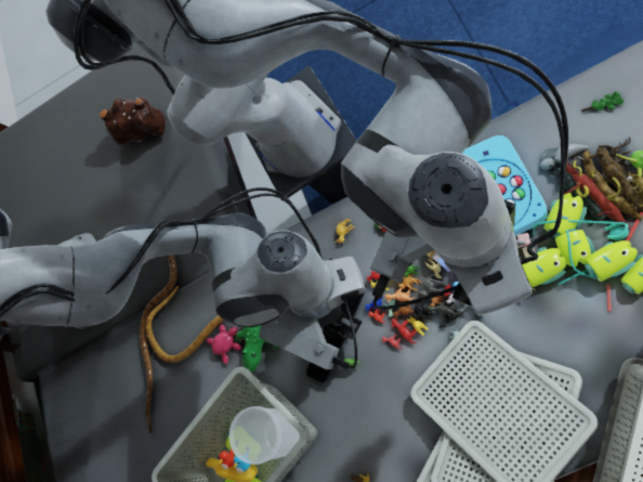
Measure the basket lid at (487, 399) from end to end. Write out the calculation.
True size ~ 26.0 cm
Edge pixels: (438, 357), (566, 466)
Size in pixels = sqrt((566 - 438)**2 + (466 - 357)**2) = 168 px
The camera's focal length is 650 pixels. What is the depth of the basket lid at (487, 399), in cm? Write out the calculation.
Depth = focal length * true size / size in pixels = 650 * 26.0 / 168 = 100.6 cm
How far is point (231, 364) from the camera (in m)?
1.316
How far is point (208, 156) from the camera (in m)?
1.477
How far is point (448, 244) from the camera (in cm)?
60.7
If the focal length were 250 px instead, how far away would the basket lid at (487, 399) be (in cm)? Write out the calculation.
Depth = focal length * true size / size in pixels = 250 * 26.0 / 168 = 38.7 cm
